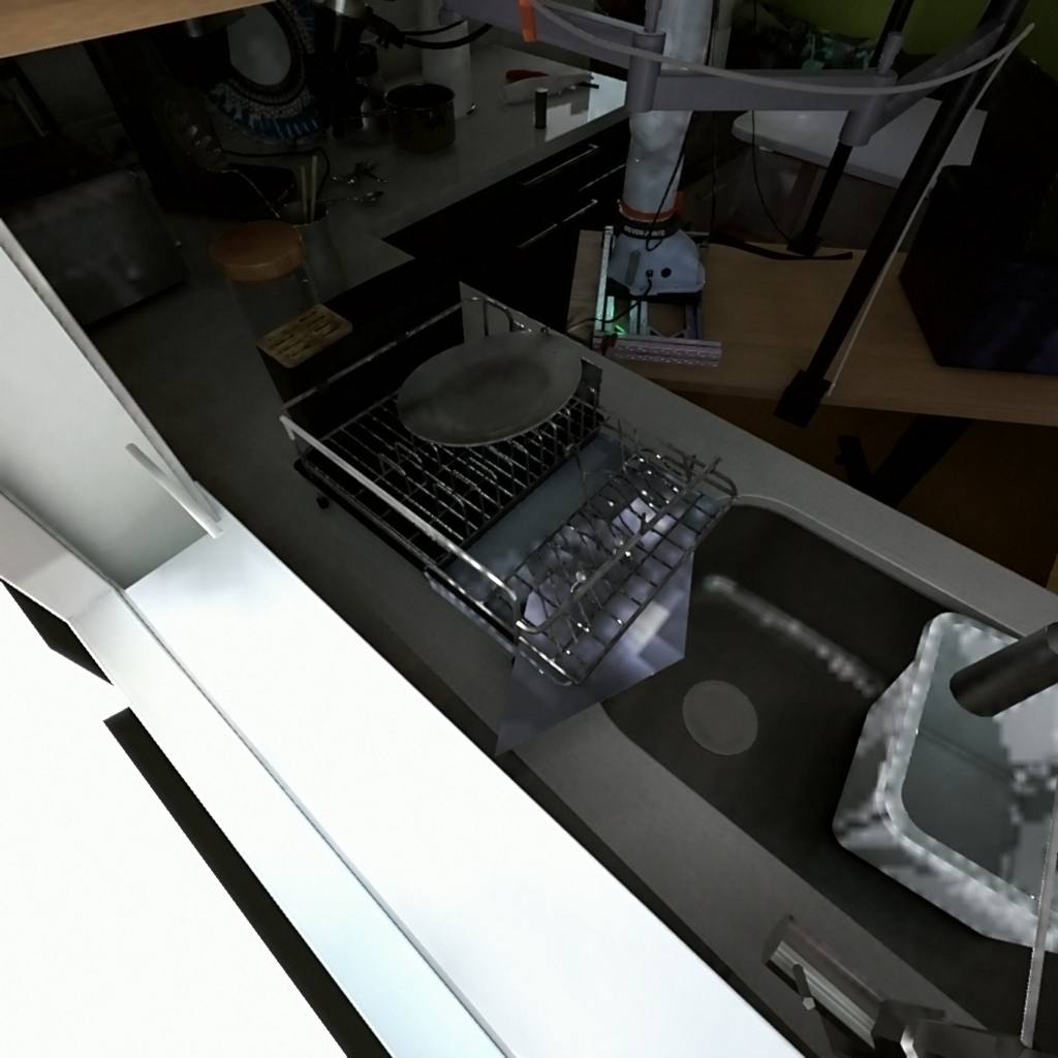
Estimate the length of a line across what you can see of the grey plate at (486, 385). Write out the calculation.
True size ~ 22.5 cm
Opposite edges: (398, 417), (580, 362)
Size in pixels = sqrt((580 - 398)**2 + (417 - 362)**2) = 190 px
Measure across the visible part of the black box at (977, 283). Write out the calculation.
True size ~ 34.7 cm
Opposite edges: (977, 196), (977, 369)
Size in pixels = 369 - 196 = 173 px
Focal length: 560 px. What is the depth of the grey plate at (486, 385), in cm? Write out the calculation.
Distance = focal length * true size / size in pixels = 560 * 22.5 / 190 = 66.3 cm
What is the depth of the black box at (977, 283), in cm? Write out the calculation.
Distance = focal length * true size / size in pixels = 560 * 34.7 / 173 = 112.3 cm
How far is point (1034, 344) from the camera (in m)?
1.116
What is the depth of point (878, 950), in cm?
48.3
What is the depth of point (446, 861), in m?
0.376
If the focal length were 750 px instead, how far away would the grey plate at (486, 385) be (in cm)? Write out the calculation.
Distance = focal length * true size / size in pixels = 750 * 22.5 / 190 = 88.8 cm
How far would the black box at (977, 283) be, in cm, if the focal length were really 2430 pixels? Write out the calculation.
Distance = focal length * true size / size in pixels = 2430 * 34.7 / 173 = 487.4 cm
